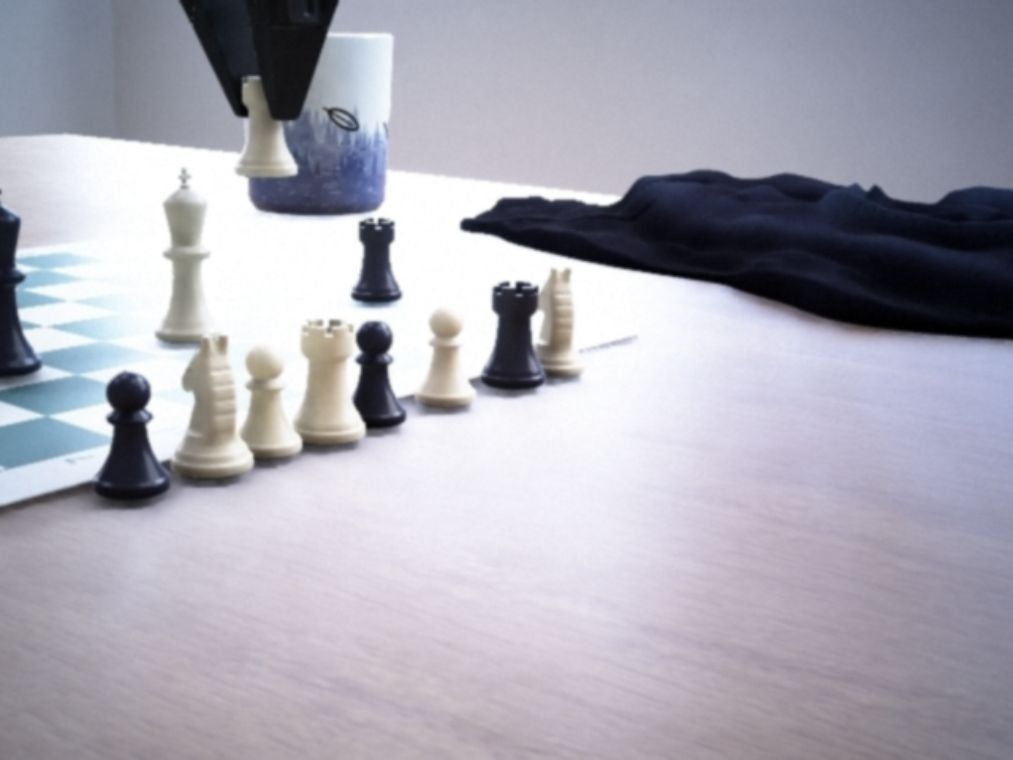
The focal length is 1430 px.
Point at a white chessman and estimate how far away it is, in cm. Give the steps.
Pixel: (254, 162)
Edges: (265, 96), (265, 176)
Span in the image = 176 − 96 = 80 px
True span ≈ 2.8 cm
Depth = focal length × true span / span in the image = 1430 × 2.8 / 80 = 50.0 cm
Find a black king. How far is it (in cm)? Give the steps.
Pixel: (8, 353)
Edges: (3, 205), (3, 378)
Span in the image = 378 − 205 = 173 px
True span ≈ 5.8 cm
Depth = focal length × true span / span in the image = 1430 × 5.8 / 173 = 47.9 cm
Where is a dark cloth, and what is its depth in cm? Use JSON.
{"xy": [950, 252], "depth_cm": 65.0}
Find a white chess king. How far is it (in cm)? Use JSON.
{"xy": [182, 217], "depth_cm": 53.7}
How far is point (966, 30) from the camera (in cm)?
208.4
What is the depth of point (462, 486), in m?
0.395
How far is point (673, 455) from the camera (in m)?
0.428
